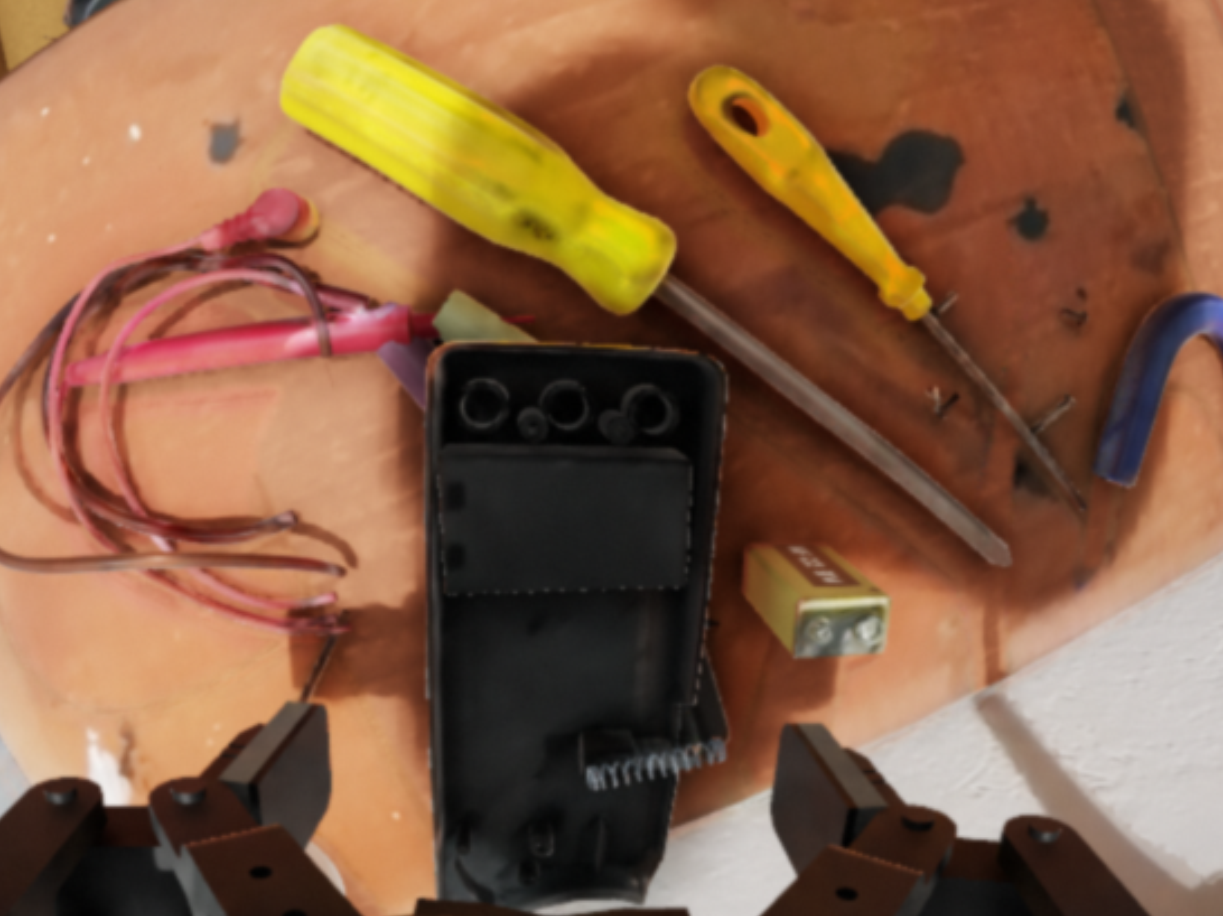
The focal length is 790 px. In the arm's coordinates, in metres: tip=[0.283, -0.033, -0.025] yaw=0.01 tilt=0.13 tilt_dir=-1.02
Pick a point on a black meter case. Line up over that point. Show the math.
Black meter case: pixel (529, 652)
Where the gripper would land: (541, 631)
Gap right in the picture: about -0.002 m
Gap up in the picture: about -0.007 m
Picture right, in the arm's axes = (cos(yaw), sin(yaw)) = (cos(0.01), sin(0.01)) = (1.000, 0.010)
Picture up, in the arm's axes = (-sin(yaw), cos(yaw)) = (-0.010, 1.000)
Move = gap right * picture right + gap up * picture up = -0.002 * (1.000, 0.010) + (-0.007) * (-0.010, 1.000) = (-0.002, -0.007) m
Target = tip + move = (0.283, -0.033) + (-0.002, -0.007) = (0.281, -0.040) m
Distance to move = sqrt((-0.002)^2 + (-0.007)^2) = 0.007 m
Lined up before the move (within 0.02 m)? 0.007 < 0.02, so yes
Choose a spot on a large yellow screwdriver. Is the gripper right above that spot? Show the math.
Large yellow screwdriver: pixel (482, 191)
Where the gripper would land: (541, 631)
Gap right in the picture: about -0.018 m
Gap up in the picture: about 0.109 m
Picture right, in the arm's axes = (cos(yaw), sin(yaw)) = (cos(0.01), sin(0.01)) = (1.000, 0.010)
Picture up, in the arm's axes = (-sin(yaw), cos(yaw)) = (-0.010, 1.000)
Move = gap right * picture right + gap up * picture up = -0.018 * (1.000, 0.010) + 0.109 * (-0.010, 1.000) = (-0.019, 0.109) m
Target = tip + move = (0.283, -0.033) + (-0.019, 0.109) = (0.264, 0.076) m
Distance to move = sqrt((-0.019)^2 + 0.109^2) = 0.111 m
Lined up (within 0.02 m)? 0.111 >= 0.02, so no
